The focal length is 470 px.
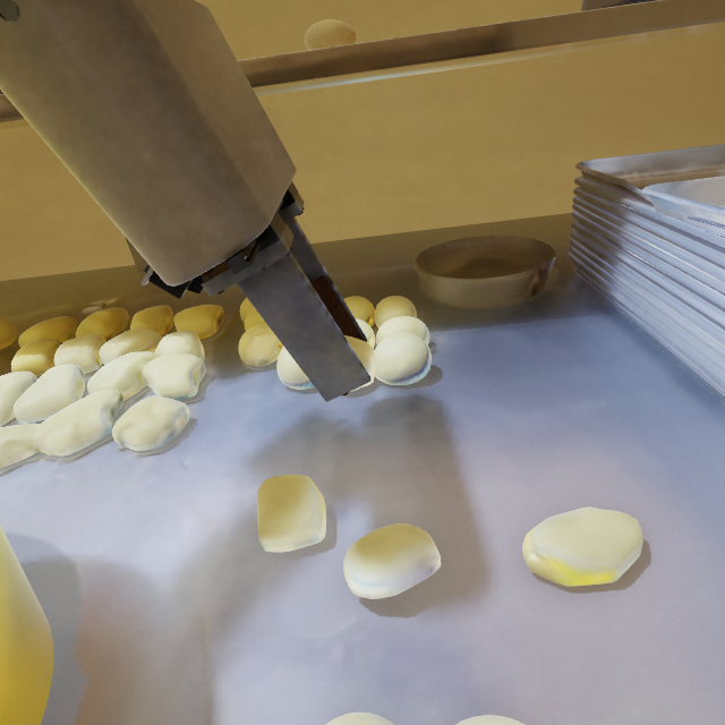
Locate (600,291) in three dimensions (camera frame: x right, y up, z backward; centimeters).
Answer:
(23.9, 7.1, -47.2)

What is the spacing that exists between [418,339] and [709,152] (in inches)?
14.96

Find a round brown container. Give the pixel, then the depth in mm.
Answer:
(441, 273), 529 mm

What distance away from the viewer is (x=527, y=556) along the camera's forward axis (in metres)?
0.216

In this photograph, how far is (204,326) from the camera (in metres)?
0.485

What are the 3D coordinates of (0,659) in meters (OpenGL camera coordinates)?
(-0.129, -0.106, -0.168)

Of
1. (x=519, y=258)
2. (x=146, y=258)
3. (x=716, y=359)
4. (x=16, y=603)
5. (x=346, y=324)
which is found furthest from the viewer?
(x=519, y=258)

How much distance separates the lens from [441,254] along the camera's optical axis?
57.4 centimetres

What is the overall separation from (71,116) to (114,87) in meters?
0.015

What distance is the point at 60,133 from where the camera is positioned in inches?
5.22

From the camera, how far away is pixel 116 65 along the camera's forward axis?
0.126 metres

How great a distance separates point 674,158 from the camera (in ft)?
1.574

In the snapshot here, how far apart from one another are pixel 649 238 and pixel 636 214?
0.122 ft

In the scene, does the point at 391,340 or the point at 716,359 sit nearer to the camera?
the point at 716,359

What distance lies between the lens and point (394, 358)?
364mm

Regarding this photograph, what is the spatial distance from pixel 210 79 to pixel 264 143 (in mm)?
43

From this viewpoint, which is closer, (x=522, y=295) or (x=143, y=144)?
(x=143, y=144)

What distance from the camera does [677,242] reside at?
12.71 inches

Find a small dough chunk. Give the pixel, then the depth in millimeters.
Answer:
[287,520], 241 millimeters
